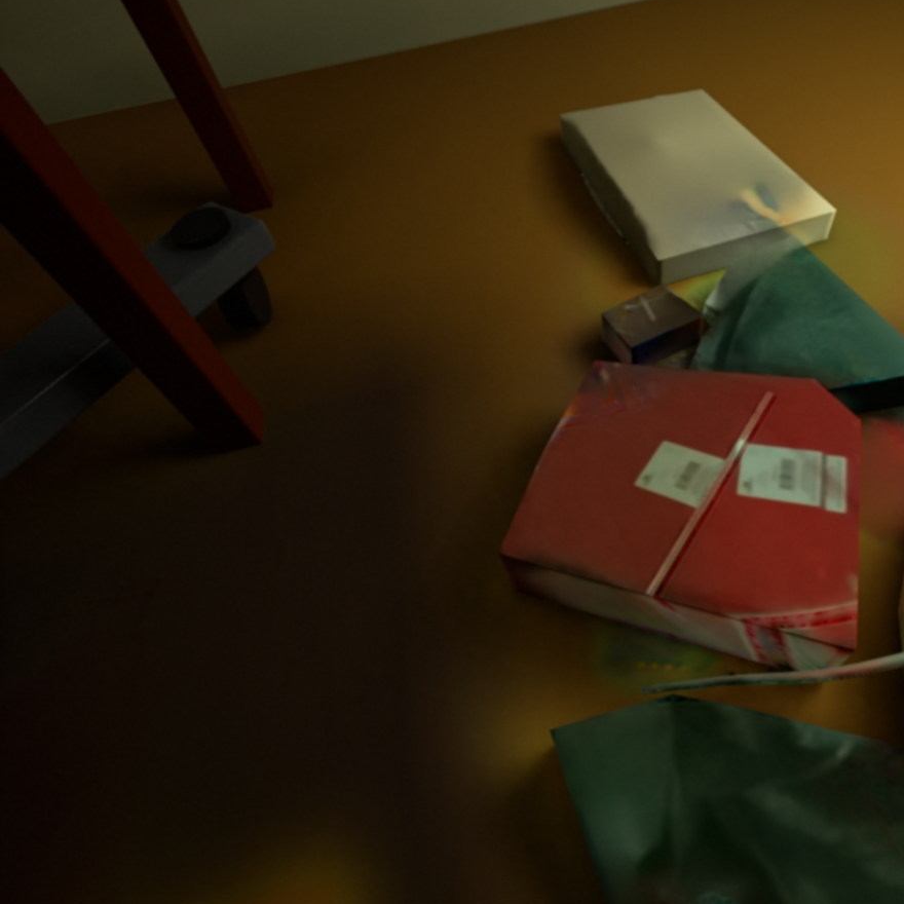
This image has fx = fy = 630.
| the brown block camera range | 59.7 centimetres |
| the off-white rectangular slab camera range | 70.7 centimetres |
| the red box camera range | 47.1 centimetres |
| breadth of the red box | 22.5 centimetres |
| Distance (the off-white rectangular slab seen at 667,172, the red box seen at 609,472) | 39.7 centimetres |
